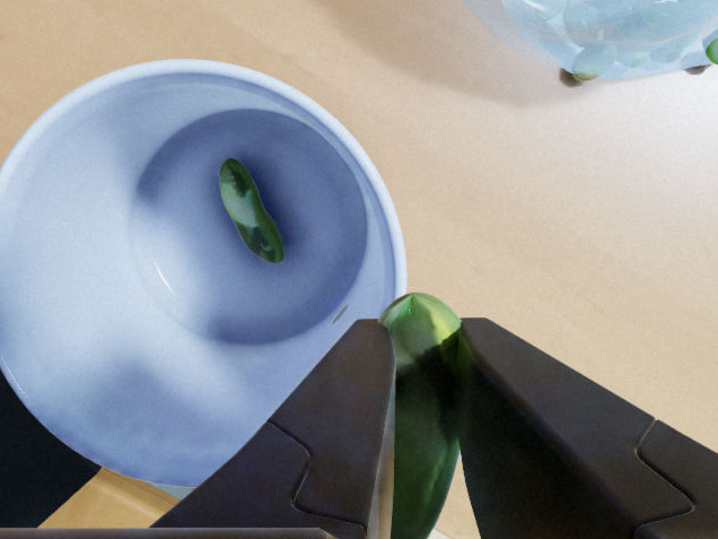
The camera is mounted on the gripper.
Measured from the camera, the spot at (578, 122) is 29 cm away.
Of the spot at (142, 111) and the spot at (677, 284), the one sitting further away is the spot at (677, 284).
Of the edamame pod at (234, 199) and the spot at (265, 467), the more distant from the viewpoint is the edamame pod at (234, 199).
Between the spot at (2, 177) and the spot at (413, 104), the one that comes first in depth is the spot at (2, 177).
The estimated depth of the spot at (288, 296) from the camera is 29 cm.
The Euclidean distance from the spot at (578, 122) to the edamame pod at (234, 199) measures 12 cm.
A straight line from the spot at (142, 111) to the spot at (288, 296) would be 10 cm long.
